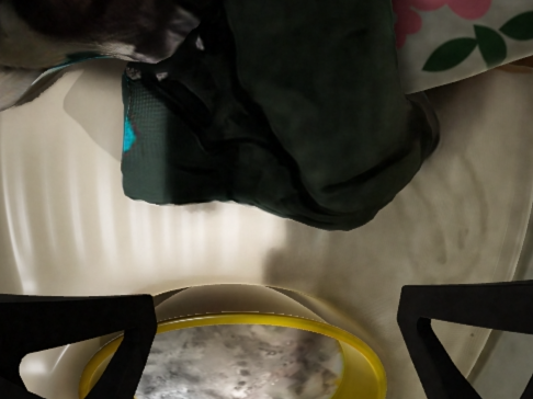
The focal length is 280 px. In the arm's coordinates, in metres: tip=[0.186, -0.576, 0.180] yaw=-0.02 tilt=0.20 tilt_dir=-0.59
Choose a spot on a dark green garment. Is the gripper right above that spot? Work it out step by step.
Dark green garment: at (242, 104)
Spot straight below the gripper: (248, 225)
Gap right in the picture: about -0.006 m
Gap up in the picture: about 0.073 m
Picture right, in the arm's axes = (cos(yaw), sin(yaw)) = (cos(-0.02), sin(-0.02)) = (1.000, -0.020)
Picture up, in the arm's axes = (-sin(yaw), cos(yaw)) = (0.020, 1.000)
Move = gap right * picture right + gap up * picture up = -0.006 * (1.000, -0.020) + 0.073 * (0.020, 1.000) = (-0.005, 0.073) m
Target = tip + move = (0.186, -0.576) + (-0.005, 0.073) = (0.181, -0.503) m
Length of the move = sqrt((-0.005)^2 + 0.073^2) = 0.073 m
Lined up (within 0.02 m)? 0.073 >= 0.02, so no
